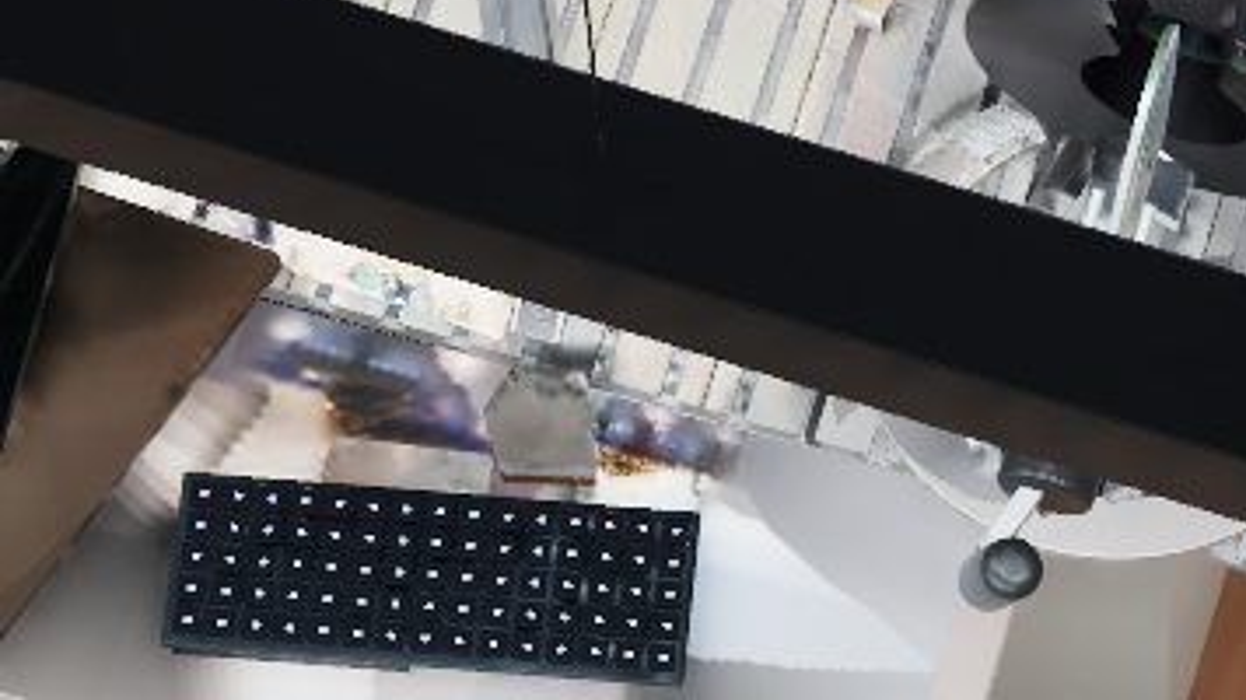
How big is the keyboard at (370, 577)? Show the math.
Real size: about 28.4 cm
Endpoints: (171, 561), (692, 603)
Size in the image = sqrt((692 - 171)^2 + (603 - 561)^2) = 523 px
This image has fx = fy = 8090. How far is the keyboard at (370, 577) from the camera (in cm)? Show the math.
Depth = focal length * real size / size in the image = 8090 * 28.4 / 523 = 439.3 cm
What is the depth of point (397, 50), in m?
2.903
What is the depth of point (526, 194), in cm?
288.1
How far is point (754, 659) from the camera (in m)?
4.407
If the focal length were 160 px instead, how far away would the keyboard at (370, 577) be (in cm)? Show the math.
Depth = focal length * real size / size in the image = 160 * 28.4 / 523 = 8.7 cm
